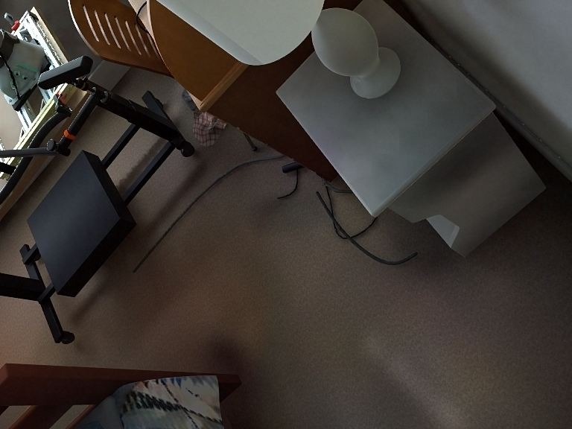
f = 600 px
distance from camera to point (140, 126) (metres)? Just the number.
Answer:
2.44
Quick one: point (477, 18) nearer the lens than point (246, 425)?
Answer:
yes
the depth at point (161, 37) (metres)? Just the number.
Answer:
1.41
